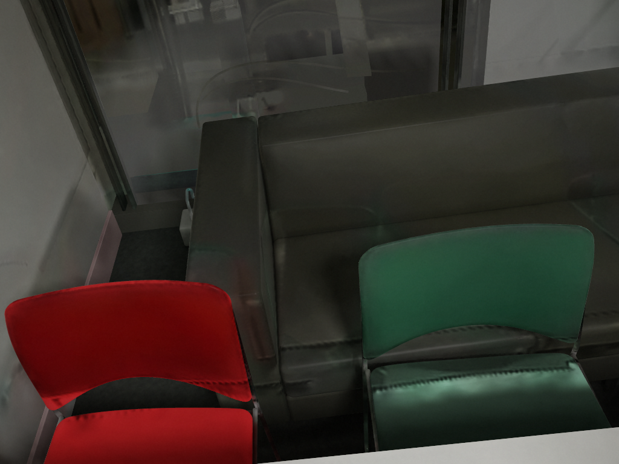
Query: Depth of the spot at (218, 238) from the viewer?
1) 1.39 metres
2) 2.83 metres
3) 1.98 metres
4) 4.04 metres
Result: 1
Query: Give me the depth of the green chair at (539, 296).
1) 0.63 metres
2) 0.33 metres
3) 1.22 metres
Result: 3
Query: How far is the red chair at (211, 350) from me, looking through this camera?
1) 0.61 metres
2) 1.20 metres
Result: 2
Query: Guess how far the spot at (269, 281) is from the lens.
1) 0.87 metres
2) 1.50 metres
3) 2.56 metres
Result: 2
Query: How far does the camera sit from the spot at (311, 365)?
1) 1.41 metres
2) 1.99 metres
3) 1.00 metres
Result: 1
